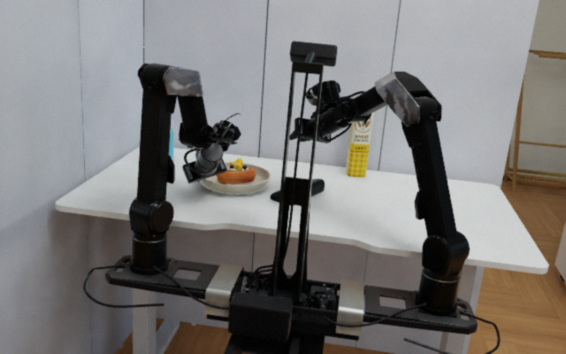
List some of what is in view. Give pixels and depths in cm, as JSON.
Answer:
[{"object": "triangular pastry", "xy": [237, 172], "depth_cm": 162.5}]

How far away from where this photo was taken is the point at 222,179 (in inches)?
64.02

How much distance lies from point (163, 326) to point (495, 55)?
1.46m

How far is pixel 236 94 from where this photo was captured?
188.1 centimetres

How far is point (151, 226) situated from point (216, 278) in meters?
0.19

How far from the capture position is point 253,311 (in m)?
1.19

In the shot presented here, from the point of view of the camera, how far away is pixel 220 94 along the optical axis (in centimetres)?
188.8

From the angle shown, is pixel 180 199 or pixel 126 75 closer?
pixel 180 199

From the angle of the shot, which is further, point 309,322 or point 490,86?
point 490,86

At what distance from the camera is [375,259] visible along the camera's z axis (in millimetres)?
1986

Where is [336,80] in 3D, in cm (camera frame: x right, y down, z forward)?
(17.0, -30.7, 182.2)

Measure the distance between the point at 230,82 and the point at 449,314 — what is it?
1.03 metres

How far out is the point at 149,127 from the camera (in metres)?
1.24

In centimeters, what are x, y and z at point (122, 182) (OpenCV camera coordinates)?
(-44.7, 1.6, 160.0)

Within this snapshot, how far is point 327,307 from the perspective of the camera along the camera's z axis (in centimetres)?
129.5

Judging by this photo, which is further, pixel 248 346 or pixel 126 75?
pixel 126 75

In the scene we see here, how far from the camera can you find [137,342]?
5.982ft

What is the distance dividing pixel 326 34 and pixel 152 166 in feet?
2.62
